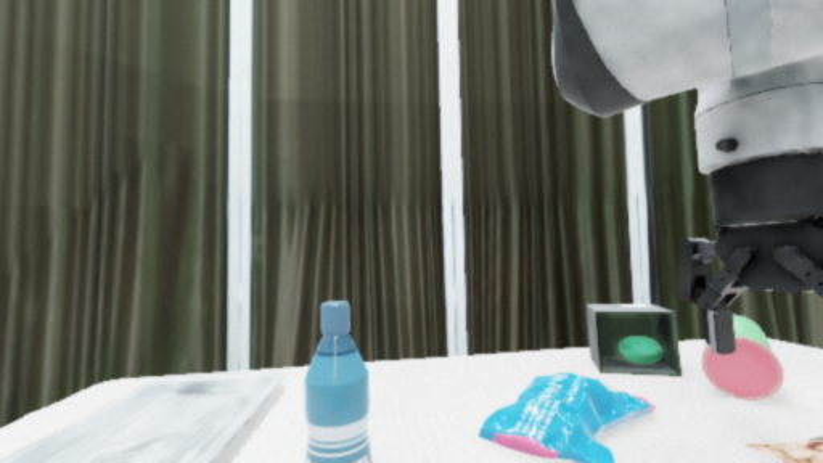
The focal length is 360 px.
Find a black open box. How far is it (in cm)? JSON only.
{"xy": [606, 322], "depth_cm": 61.9}
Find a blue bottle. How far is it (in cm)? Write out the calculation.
Pixel: (331, 439)
Opposite edges: (303, 399), (369, 397)
Apparent size = √((369 − 303)² + (399 − 397)²) = 66 px
Physical size ≈ 4.2 cm
Depth = focal length × physical size ÷ apparent size = 360 × 4.2 ÷ 66 = 22.9 cm
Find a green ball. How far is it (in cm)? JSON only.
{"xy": [638, 354], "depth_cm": 55.2}
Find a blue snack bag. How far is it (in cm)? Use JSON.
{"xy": [560, 407], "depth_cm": 34.3}
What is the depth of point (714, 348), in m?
0.326
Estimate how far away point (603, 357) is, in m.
0.605
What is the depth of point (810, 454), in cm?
25.2
